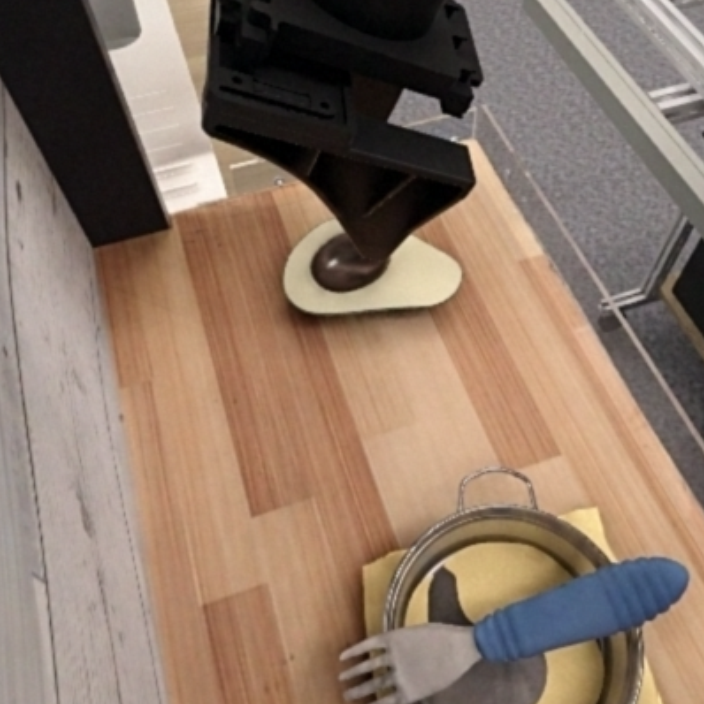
How far is the blue-handled utensil @ (x=628, y=582) from me, looking through this camera? Reply in plain English. -> Around 26.6 cm.
The spot at (x=510, y=393) or the spot at (x=218, y=642): which one is nearer the camera? Reply in plain English. -> the spot at (x=218, y=642)
Where along the depth axis is the spot at (x=519, y=301), counting from the camera? Reply in plain English. -> I'd estimate 39.4 cm.
How far is the spot at (x=572, y=117) from where the picture was taken? Reply in plain English. -> 134.2 cm, roughly.
